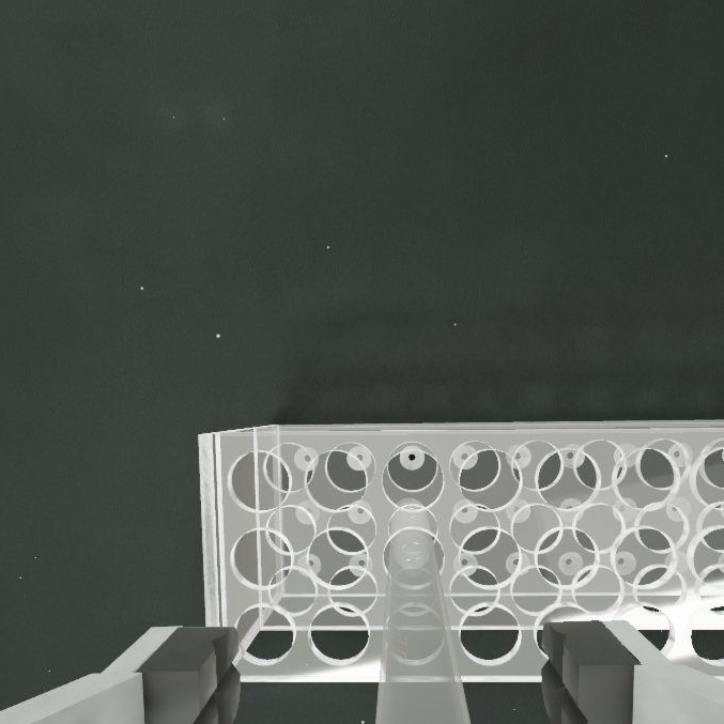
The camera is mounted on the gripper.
The distance separating the surface at (510, 413) and the surface at (679, 415) is roughly eight centimetres.
The camera sees the surface at (510, 413) at a depth of twenty-one centimetres.
The surface at (314, 288) appears at a camera distance of twenty-two centimetres.
The surface at (433, 280) and the surface at (671, 171) sit about twelve centimetres from each other.
Measured point to point, the surface at (231, 363) and the surface at (569, 3) are twenty-two centimetres apart.
The camera is separated from the surface at (569, 3) by twenty-two centimetres.
From where the picture was taken, the surface at (433, 280) is about twenty-two centimetres away.
